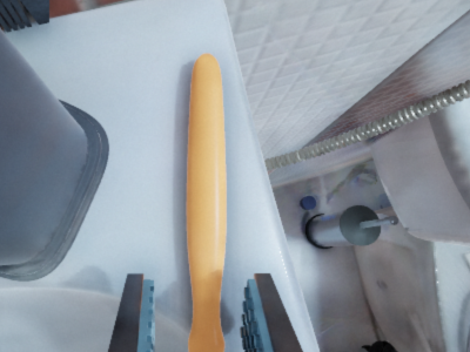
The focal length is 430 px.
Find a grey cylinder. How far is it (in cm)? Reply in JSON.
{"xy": [335, 223], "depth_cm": 102.3}
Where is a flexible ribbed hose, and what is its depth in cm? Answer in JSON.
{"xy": [445, 96], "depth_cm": 36.6}
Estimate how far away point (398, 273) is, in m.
0.96
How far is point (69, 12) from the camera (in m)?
0.17
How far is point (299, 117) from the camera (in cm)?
45.3
